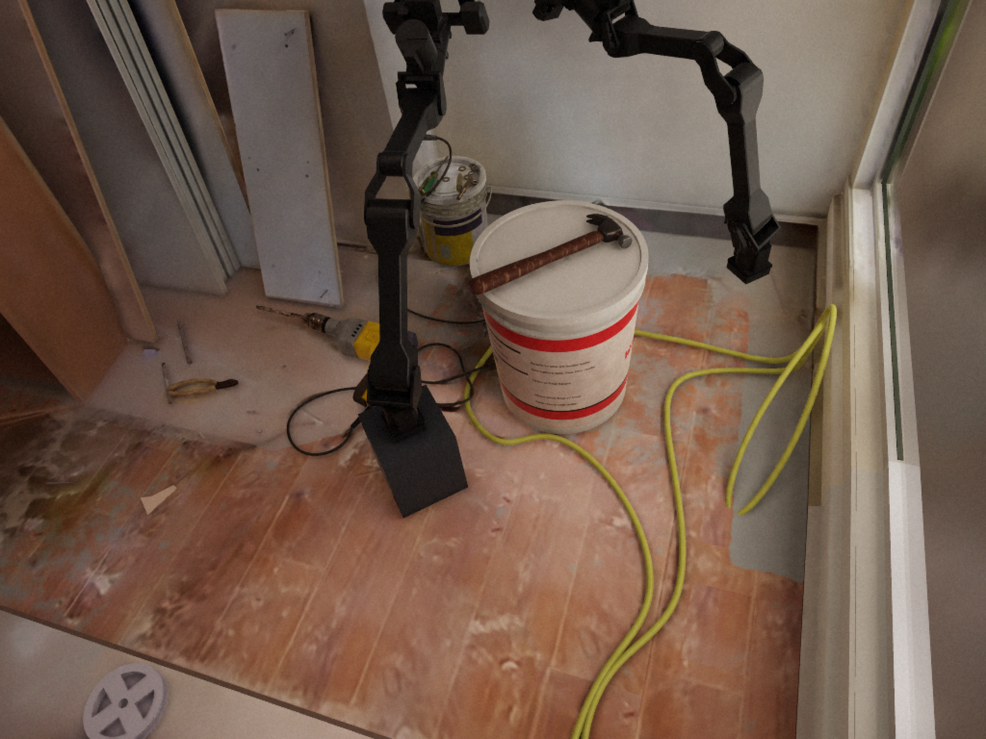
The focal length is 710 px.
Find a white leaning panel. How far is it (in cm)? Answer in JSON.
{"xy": [279, 65], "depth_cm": 151.3}
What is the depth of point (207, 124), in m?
1.61
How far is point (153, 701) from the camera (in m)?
1.18
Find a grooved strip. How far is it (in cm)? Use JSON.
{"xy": [227, 249], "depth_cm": 187.3}
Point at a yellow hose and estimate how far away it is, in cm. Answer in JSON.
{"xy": [584, 726], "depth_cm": 110.0}
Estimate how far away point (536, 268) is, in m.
1.25
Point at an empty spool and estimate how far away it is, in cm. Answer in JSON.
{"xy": [122, 711], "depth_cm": 117.1}
